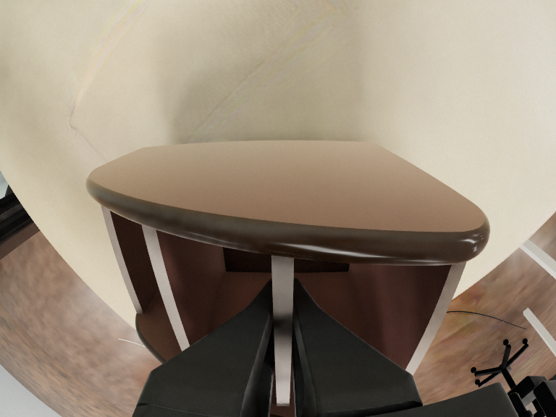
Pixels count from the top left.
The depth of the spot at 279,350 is 80 mm.
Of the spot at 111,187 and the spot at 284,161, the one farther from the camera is the spot at 284,161.
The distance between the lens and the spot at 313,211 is 61 mm.
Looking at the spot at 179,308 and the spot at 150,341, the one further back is the spot at 150,341.
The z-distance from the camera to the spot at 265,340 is 65 mm.
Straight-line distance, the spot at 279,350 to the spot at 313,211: 50 mm.
